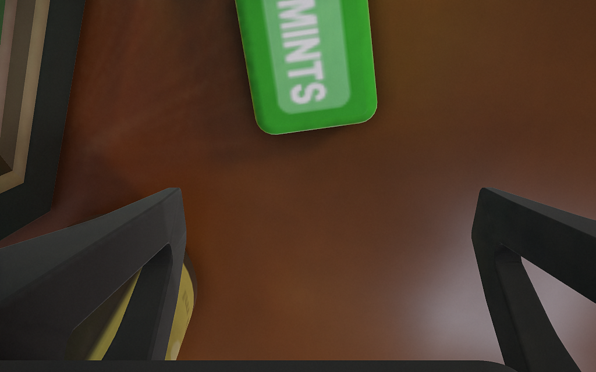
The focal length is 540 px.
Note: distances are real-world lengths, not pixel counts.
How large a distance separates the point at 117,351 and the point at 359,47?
0.141m

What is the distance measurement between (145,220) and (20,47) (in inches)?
5.03

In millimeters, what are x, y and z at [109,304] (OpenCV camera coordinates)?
(-63, 40, 180)

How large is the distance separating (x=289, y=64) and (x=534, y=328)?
0.132 metres

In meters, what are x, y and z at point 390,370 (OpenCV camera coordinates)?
(0.008, 0.016, 0.046)

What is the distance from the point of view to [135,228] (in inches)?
3.63

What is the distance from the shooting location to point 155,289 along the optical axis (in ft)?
0.364

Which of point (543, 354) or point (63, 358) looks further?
point (543, 354)

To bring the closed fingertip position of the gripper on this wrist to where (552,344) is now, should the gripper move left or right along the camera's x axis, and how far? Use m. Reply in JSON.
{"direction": "right", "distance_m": 0.042}

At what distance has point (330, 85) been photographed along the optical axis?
20.6 cm

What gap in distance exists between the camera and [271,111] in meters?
0.209

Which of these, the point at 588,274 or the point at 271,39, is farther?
the point at 271,39

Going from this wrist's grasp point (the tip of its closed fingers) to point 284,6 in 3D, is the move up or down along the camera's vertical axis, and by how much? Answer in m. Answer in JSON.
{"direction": "up", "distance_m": 0.072}

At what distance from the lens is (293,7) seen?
19.6 cm

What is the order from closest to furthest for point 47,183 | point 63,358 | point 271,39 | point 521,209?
point 63,358 < point 521,209 < point 271,39 < point 47,183

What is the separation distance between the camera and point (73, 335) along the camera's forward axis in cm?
15.9

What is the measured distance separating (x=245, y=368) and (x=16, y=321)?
28mm

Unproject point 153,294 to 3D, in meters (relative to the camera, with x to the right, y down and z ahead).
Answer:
(-0.030, 0.022, 0.110)

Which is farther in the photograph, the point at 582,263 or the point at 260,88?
the point at 260,88

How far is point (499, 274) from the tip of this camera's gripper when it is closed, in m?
0.040

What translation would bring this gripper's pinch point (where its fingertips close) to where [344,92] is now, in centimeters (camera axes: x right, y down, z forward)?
(1.0, -4.2, 7.9)

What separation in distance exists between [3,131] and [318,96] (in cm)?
11.7

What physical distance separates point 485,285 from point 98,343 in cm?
11.4

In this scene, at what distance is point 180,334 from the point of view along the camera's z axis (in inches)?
8.48

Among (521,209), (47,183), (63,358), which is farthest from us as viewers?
(47,183)

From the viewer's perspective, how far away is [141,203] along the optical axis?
10.4 centimetres

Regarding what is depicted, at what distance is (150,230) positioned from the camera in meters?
0.100
